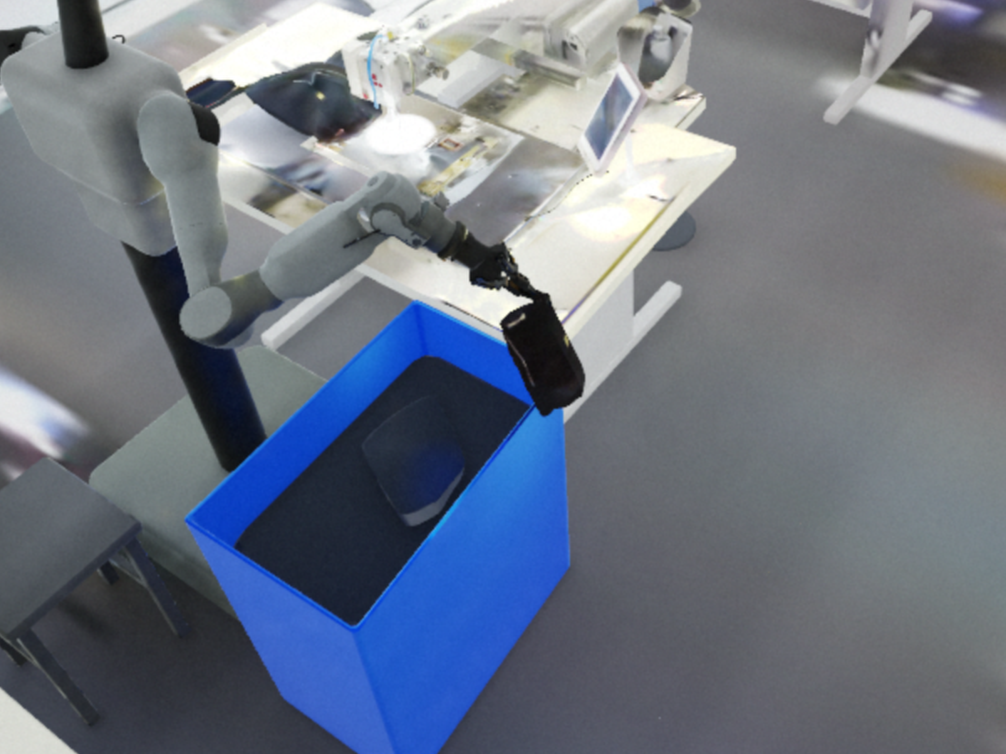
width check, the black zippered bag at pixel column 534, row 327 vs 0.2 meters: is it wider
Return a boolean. false
